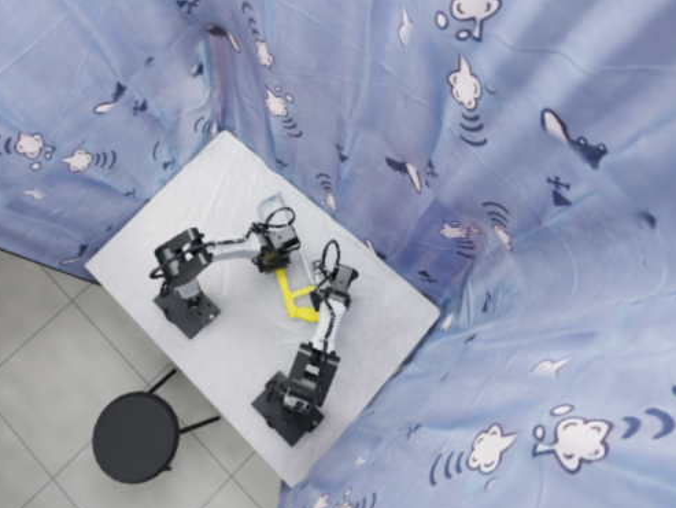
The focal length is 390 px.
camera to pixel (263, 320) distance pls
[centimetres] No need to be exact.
125 centimeters
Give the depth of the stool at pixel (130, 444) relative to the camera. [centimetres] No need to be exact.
134 centimeters
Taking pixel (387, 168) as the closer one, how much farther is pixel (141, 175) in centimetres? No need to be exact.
18 centimeters
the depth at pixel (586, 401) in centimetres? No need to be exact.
46 centimeters
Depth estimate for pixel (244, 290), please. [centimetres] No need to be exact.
127 centimeters
